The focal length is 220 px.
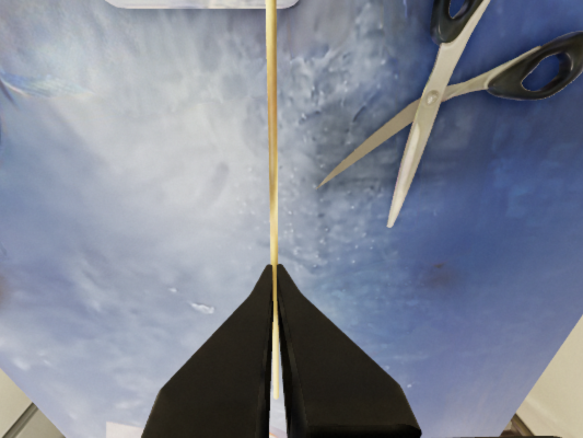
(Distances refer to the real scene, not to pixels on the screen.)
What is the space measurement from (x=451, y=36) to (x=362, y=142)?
3.67 inches

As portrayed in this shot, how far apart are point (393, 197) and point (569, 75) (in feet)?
0.513

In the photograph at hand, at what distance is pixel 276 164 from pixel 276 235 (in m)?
0.033

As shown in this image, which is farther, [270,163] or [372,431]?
[270,163]

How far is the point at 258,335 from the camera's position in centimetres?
5.5

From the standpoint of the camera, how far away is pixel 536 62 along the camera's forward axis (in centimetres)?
19.1

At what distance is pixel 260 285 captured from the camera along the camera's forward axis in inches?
3.34

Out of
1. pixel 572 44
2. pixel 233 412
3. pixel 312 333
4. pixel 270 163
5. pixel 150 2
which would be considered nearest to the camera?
pixel 233 412

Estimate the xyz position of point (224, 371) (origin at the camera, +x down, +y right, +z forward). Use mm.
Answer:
(31, -14, 43)

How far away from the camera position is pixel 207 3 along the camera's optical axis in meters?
0.148

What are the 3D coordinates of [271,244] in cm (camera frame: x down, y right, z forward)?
(1.2, -1.1, 10.4)

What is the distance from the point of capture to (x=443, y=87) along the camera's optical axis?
0.194 meters

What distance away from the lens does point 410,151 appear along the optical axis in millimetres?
216

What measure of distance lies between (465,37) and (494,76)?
0.043 meters

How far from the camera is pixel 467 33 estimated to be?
0.179m

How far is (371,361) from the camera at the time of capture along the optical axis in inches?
1.92

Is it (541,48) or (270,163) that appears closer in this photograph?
(270,163)

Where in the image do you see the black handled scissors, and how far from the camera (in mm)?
[440,33], 176 mm
